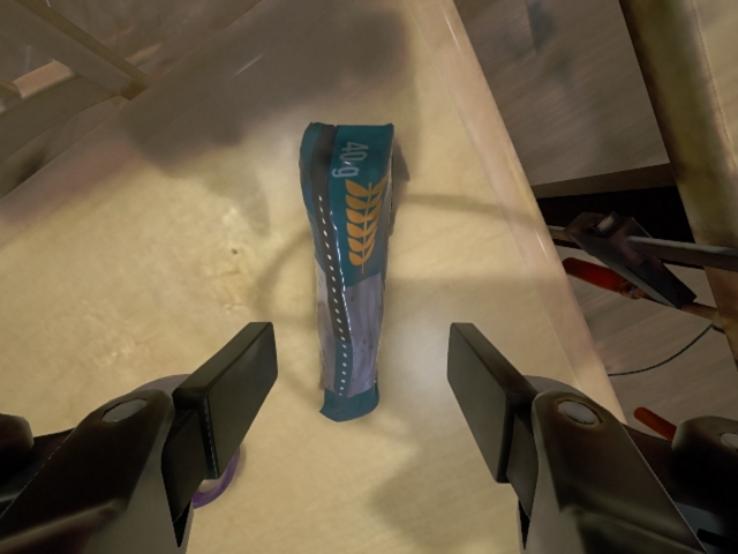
> What's the camera depth reading for the snack bar wrapper located at [352, 247], in centimetres?
About 11.1cm.
> If I'm looking through this camera, how far away is the spot at [49, 207], in centimetres?
About 13.7cm.
> For this image, determine the depth of the spot at [499, 201]. (in centimetres)
About 13.8cm.
> If I drew a straight line from the spot at [359, 83] to the snack bar wrapper located at [352, 247], how long would it be, in centimetres?
About 8.2cm.
> What distance is the spot at [684, 236] from the camera at, in centimetres?
About 20.8cm.
> Of the two, the spot at [142, 118] and the spot at [596, 164], which is closest to the camera?
The spot at [142, 118].
> Give me the depth of the spot at [375, 236]. (in centimetres)
About 12.4cm.
> what's the real distance the spot at [596, 164] to the spot at [684, 236]
(in centimetres)
About 89.2cm.
